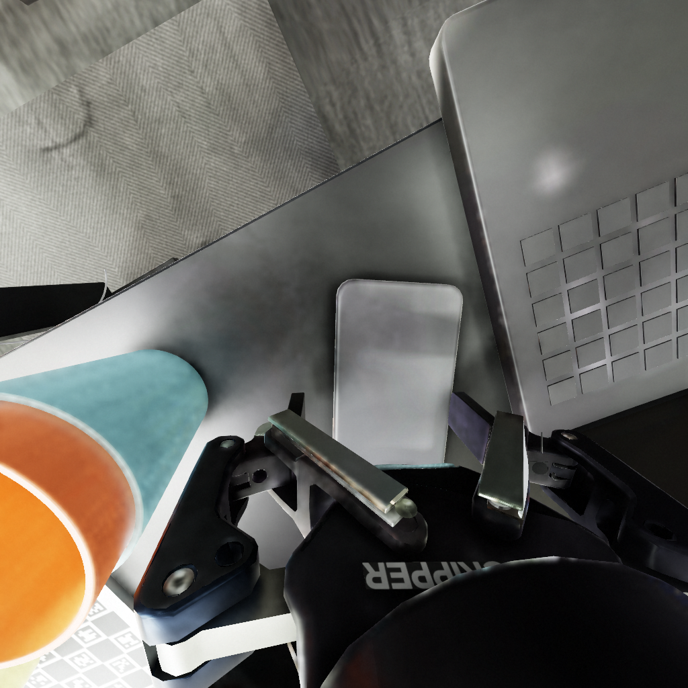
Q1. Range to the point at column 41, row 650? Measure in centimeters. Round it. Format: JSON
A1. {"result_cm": 8}

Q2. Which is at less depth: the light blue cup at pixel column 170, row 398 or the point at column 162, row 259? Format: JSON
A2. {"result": "light blue cup at pixel column 170, row 398"}

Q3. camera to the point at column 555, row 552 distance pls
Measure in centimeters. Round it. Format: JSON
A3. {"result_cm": 7}

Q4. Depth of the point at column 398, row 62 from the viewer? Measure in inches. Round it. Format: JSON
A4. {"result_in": 29}

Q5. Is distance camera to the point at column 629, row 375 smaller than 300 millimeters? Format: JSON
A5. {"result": true}

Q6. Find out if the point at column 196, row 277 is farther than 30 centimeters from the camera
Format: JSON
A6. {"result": false}

